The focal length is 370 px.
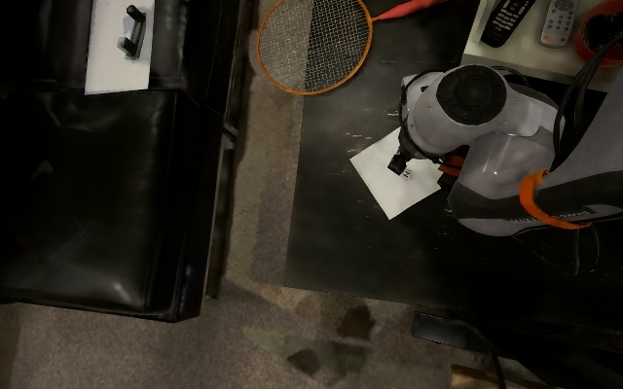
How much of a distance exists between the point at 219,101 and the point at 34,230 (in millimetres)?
640

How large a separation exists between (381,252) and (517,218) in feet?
1.44

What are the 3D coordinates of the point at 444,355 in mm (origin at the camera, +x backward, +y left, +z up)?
(-1098, -394, -477)

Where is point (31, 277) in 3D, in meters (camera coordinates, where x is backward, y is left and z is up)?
(-1.014, 0.765, -0.228)

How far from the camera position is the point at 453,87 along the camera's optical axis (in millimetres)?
407

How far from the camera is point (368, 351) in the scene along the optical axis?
1145mm

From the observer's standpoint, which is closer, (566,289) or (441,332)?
(566,289)

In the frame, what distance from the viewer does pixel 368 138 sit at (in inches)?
33.65

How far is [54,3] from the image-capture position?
1.13 metres

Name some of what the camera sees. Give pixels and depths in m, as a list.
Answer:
- grey remote control (561,20): 0.704 m
- badminton racket (423,4): 0.855 m
- black cord (495,361): 0.479 m

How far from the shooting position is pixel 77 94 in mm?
1093

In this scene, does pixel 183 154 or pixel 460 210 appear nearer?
pixel 460 210

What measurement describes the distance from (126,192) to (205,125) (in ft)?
0.97

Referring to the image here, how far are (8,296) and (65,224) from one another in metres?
0.32

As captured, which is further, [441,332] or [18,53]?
[18,53]

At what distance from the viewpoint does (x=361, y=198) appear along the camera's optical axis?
0.83 meters

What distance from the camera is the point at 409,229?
2.634ft

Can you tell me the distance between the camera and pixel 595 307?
70.7 centimetres
